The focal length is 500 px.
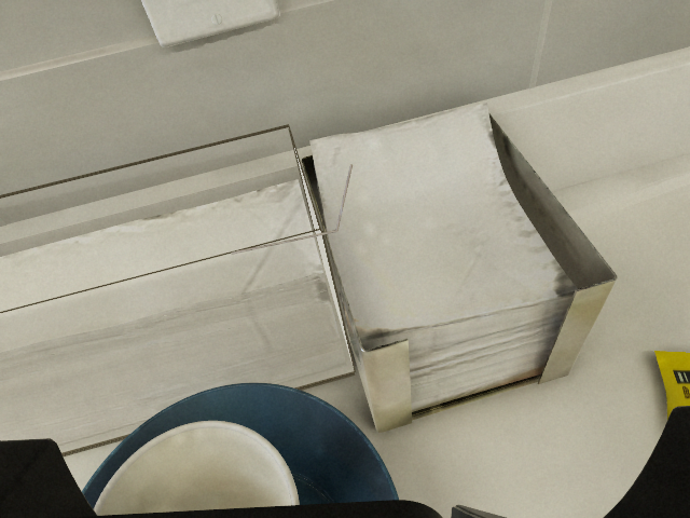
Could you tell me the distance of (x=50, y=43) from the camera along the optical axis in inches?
10.95

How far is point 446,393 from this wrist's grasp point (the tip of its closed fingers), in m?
0.190

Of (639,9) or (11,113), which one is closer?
(11,113)

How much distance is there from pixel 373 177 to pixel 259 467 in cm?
19.2

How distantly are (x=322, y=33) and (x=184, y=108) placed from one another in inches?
3.94

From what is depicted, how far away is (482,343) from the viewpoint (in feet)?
0.989

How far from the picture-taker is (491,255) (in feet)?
1.004

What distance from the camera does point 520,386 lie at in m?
0.342

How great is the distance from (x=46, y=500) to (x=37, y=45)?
0.300 m

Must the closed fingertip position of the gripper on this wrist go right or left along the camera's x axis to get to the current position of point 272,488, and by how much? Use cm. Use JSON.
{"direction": "left", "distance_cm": 4.1}

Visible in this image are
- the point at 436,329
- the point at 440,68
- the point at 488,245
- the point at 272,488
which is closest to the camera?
the point at 272,488

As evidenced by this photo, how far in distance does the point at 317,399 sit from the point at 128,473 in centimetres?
10.2

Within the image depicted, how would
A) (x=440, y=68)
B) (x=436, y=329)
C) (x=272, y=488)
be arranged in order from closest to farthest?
1. (x=272, y=488)
2. (x=436, y=329)
3. (x=440, y=68)

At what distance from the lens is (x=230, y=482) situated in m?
0.270

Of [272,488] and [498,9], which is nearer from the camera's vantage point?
[272,488]

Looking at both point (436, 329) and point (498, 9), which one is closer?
point (436, 329)

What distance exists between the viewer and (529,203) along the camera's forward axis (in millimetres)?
334

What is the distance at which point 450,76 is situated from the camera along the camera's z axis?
1.176 feet

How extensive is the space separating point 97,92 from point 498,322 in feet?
0.900

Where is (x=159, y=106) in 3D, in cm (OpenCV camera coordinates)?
(-11.8, -9.7, 32.0)

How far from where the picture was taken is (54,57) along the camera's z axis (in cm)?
28.4

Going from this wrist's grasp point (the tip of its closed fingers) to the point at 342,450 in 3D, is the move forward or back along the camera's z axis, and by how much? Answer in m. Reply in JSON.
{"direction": "forward", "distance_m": 0.134}

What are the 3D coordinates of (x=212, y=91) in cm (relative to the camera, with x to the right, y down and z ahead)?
(-8.4, -10.7, 32.2)

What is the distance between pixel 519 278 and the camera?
0.292 m

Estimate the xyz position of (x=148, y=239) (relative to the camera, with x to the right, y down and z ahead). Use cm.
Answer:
(-11.8, -1.2, 30.1)

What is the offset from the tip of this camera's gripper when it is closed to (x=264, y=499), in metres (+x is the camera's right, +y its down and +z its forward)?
(-0.048, 0.055, 0.131)

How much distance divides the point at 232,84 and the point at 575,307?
0.244 metres
